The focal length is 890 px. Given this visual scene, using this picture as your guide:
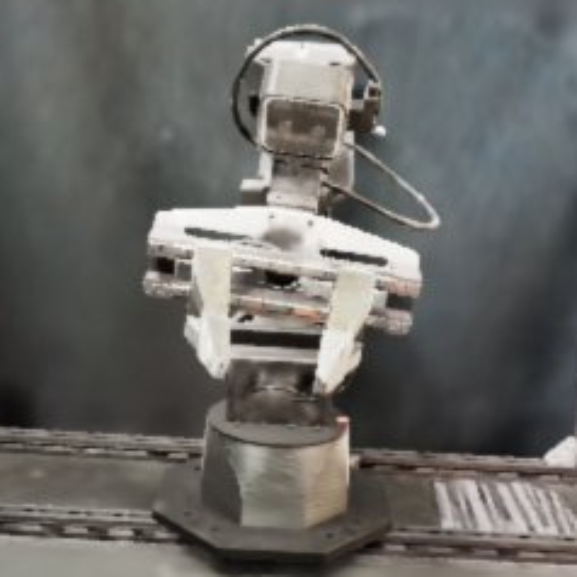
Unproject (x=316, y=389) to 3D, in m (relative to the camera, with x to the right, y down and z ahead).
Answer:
(0.013, 0.047, 0.413)

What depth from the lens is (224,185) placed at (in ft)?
3.059

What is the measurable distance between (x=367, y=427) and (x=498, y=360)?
16.4cm

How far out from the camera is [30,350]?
0.922 metres

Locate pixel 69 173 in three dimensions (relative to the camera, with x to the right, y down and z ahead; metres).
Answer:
(-0.211, -0.110, 0.864)

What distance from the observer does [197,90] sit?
2.986ft

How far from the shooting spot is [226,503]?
0.728 metres

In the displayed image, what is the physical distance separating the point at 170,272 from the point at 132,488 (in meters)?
0.402

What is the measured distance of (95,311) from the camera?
0.911m

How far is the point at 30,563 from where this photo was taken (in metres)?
0.691

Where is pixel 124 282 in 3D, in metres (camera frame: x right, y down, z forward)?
(-0.167, -0.005, 0.905)

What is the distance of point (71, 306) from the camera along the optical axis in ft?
2.969

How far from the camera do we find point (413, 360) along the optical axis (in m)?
0.942

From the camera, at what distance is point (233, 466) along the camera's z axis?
716 mm
